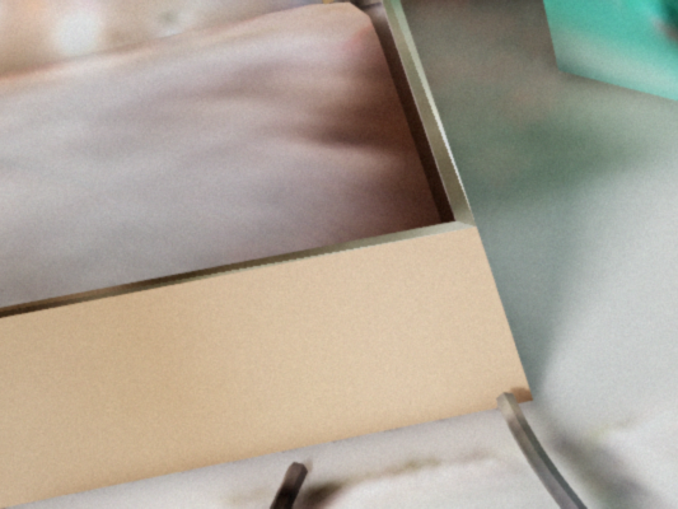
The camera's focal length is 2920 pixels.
For this image, determine the depth of the spot at pixel [172, 60]. Give it in cm. Roughly is fine. Digits only.
=> 60
Is the separation between the spot at pixel [215, 248] and the camera under 80 cm? Answer yes or no.
=> Yes
For this image, determine the depth of the spot at pixel [352, 288]. Give it in cm. Roughly is fine. Digits only.
=> 49
What is the depth value of the spot at pixel [473, 348] in cm? Roughly is fine. Digits only.
=> 50
